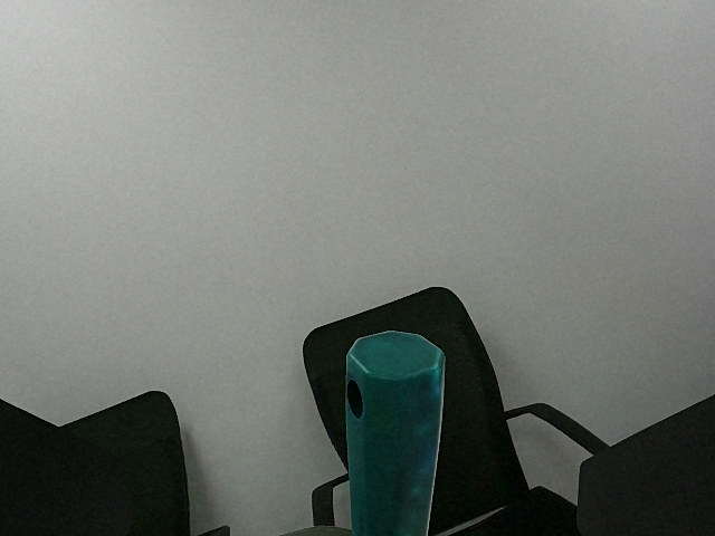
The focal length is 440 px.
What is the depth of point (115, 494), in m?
0.068
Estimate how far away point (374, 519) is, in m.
0.109
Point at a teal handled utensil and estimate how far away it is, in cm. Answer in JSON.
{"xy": [383, 482], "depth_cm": 10.4}
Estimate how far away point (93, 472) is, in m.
0.062
